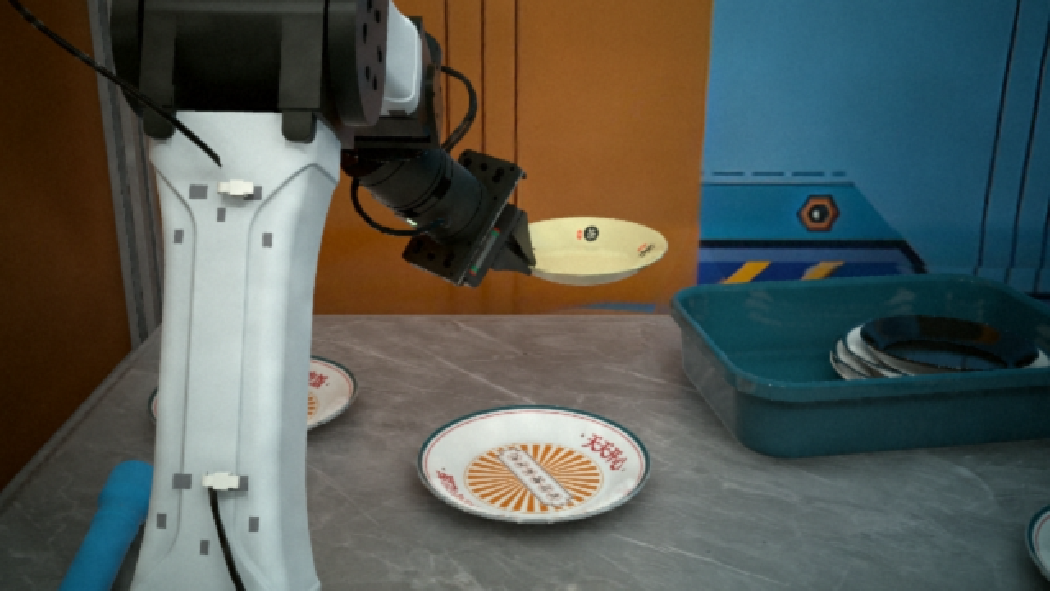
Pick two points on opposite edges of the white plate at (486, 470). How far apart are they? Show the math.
True span: about 17.7 cm
Opposite edges: (415, 464), (651, 464)
Apparent span = 651 - 415 = 236 px
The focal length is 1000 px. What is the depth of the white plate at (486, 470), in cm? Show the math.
Depth = focal length * true span / apparent span = 1000 * 17.7 / 236 = 75.0 cm
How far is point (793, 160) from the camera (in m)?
1.092
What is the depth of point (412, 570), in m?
0.660
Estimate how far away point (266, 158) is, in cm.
36.2
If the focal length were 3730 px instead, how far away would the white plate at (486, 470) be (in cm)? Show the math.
Depth = focal length * true span / apparent span = 3730 * 17.7 / 236 = 279.8 cm
